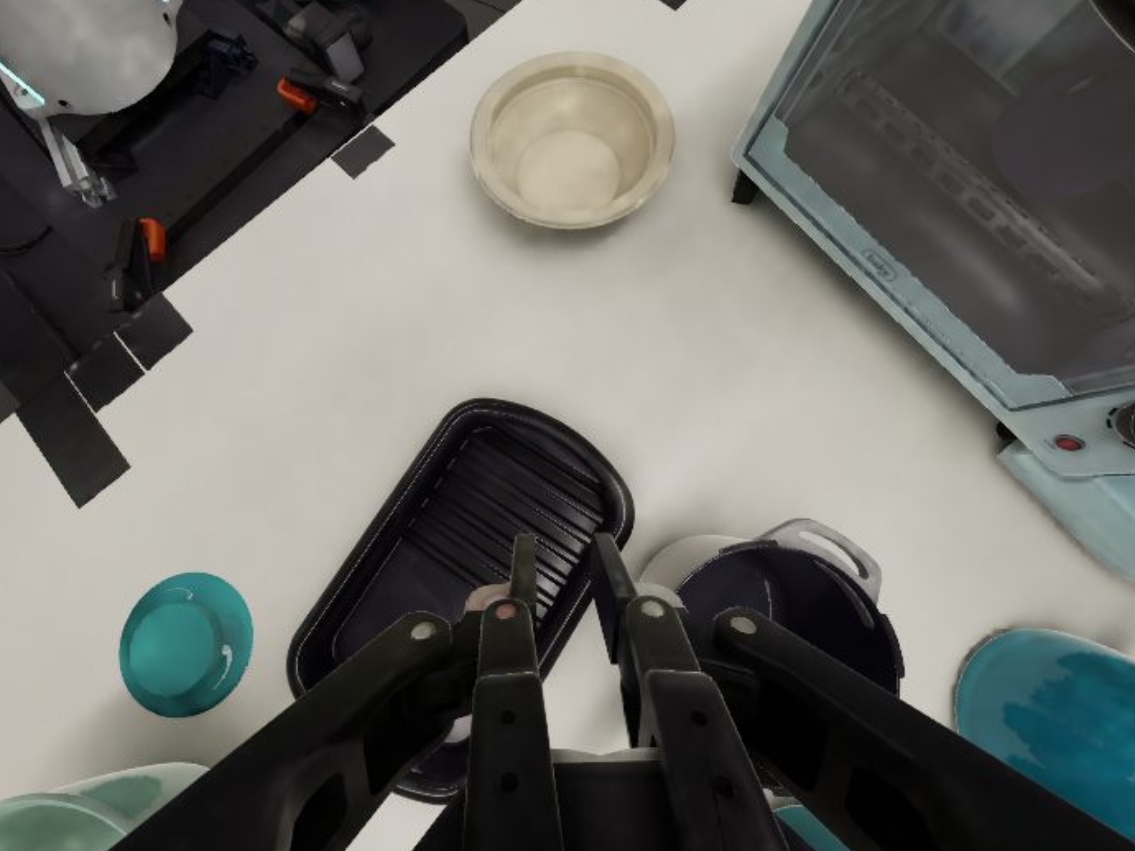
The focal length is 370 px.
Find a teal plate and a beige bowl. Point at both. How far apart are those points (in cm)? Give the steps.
Teal plate: at (181, 662), depth ~ 26.2 cm
Beige bowl: at (571, 130), depth ~ 32.7 cm
Offset in the image plane ~ 51.5 cm
Depth offset = 32.7 - 26.2 = 6.5 cm
Distance = sqrt(offset in the image plane**2 + depth offset**2) = sqrt(51.5**2 + 6.5**2) = 51.9 cm
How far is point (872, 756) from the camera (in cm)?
6.0
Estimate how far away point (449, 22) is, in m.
0.405
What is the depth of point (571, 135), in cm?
32.6
